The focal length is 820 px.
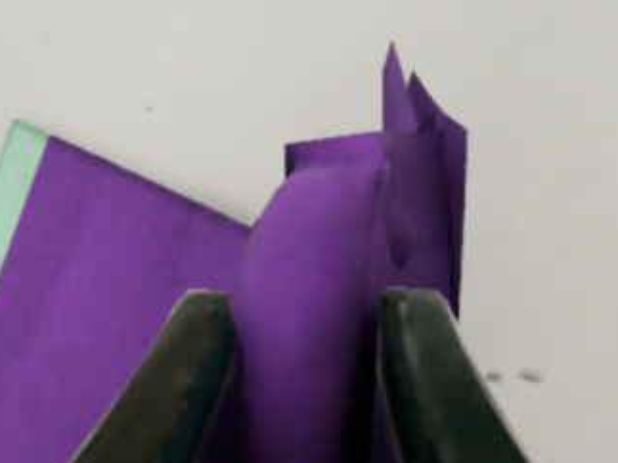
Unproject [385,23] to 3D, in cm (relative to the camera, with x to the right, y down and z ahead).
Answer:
(2.9, -7.8, 31.3)

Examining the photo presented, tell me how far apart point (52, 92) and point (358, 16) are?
0.162 m

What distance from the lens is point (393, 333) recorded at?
0.231 ft

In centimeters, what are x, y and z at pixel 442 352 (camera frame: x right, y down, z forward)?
(1.1, 1.0, 6.8)

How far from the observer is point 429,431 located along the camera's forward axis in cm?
5.9

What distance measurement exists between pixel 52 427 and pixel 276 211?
315 millimetres

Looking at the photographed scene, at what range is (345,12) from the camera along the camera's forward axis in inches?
12.72

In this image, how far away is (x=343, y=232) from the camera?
79 mm

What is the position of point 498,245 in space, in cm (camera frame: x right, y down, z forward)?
(6.5, 0.5, 27.8)

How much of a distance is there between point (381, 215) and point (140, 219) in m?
0.278

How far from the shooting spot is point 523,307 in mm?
271

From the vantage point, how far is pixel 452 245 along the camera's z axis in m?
0.129

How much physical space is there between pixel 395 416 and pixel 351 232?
23 mm

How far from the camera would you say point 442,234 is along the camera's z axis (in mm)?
126

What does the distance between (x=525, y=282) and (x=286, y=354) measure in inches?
8.38

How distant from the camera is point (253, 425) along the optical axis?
0.238ft

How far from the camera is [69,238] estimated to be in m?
0.374
